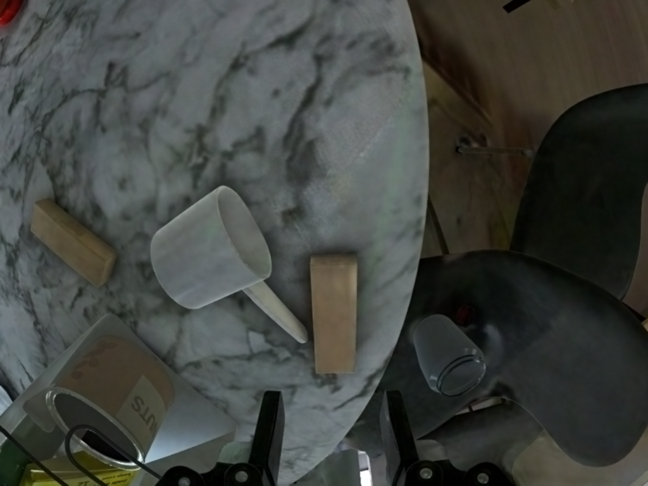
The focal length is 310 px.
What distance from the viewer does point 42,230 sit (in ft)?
0.50

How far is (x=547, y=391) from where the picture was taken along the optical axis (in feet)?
1.34

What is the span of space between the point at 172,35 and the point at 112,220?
0.392 ft

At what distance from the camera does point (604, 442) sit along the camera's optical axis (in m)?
0.25

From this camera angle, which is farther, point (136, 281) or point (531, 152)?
point (531, 152)

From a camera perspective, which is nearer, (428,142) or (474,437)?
(428,142)

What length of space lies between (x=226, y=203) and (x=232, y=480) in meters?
0.13

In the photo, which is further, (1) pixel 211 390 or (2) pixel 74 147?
(1) pixel 211 390

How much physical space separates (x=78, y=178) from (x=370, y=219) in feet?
0.63

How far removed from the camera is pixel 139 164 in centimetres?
15.6

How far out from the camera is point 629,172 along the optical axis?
0.43m

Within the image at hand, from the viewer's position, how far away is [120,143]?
0.496 ft

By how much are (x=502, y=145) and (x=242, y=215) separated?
0.98 metres

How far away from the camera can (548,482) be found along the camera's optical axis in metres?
0.70

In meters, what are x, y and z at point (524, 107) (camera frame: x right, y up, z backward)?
(0.674, 0.453, -0.814)

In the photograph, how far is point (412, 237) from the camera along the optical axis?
17.1cm

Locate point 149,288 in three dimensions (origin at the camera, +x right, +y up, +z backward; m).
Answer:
(-0.115, -0.030, -0.181)
